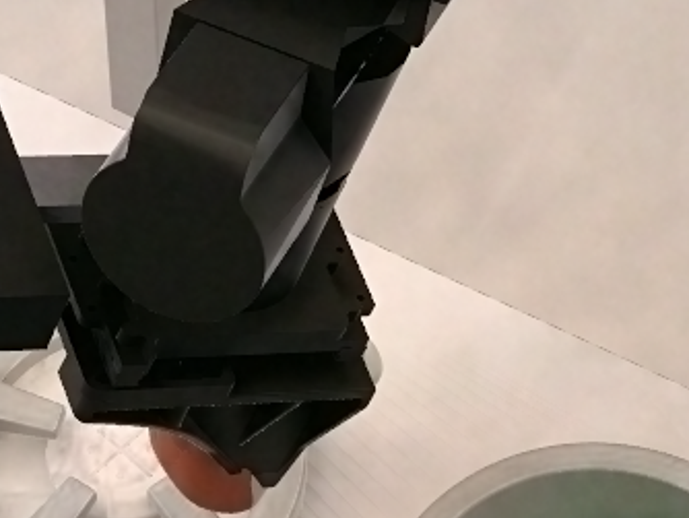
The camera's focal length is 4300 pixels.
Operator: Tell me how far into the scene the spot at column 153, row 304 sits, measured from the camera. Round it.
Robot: 1.2 metres
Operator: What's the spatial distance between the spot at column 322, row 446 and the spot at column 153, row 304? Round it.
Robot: 0.3 metres
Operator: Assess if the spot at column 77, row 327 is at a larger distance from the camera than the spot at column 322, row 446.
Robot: no
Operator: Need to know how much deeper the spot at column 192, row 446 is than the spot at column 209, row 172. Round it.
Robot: 0.2 metres
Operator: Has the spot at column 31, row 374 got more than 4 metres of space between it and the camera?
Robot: no
